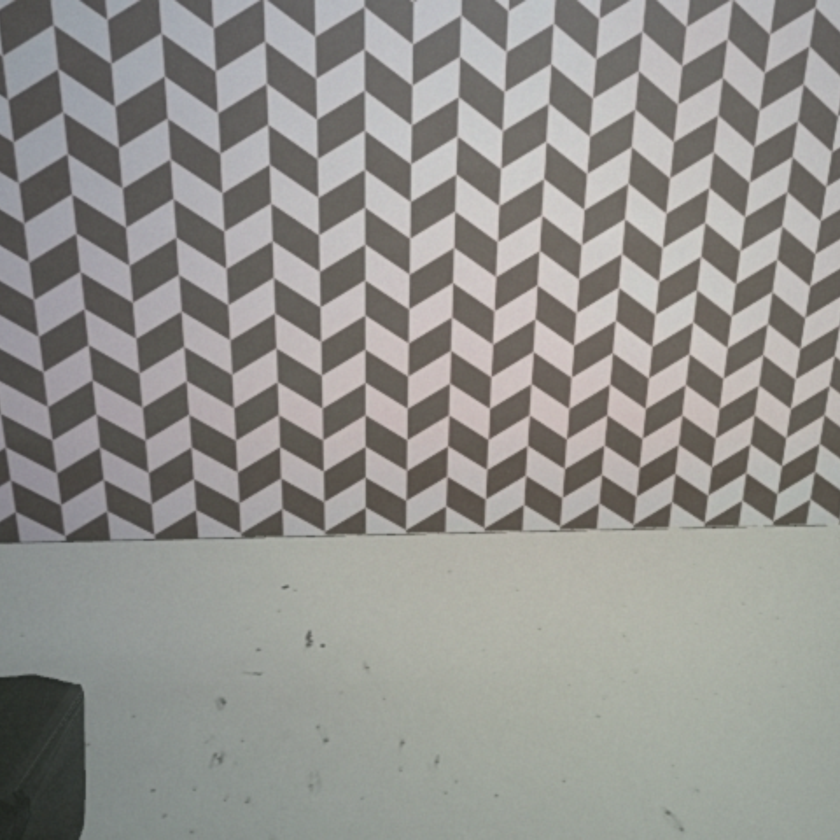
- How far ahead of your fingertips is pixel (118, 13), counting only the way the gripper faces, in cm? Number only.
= 31.3
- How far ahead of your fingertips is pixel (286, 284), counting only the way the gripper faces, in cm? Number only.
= 35.9
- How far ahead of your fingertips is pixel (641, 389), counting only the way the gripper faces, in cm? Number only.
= 41.0
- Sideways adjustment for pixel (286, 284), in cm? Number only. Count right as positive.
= -13.0
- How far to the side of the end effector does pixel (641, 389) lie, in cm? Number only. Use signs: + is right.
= 8.0
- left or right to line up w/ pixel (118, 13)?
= left
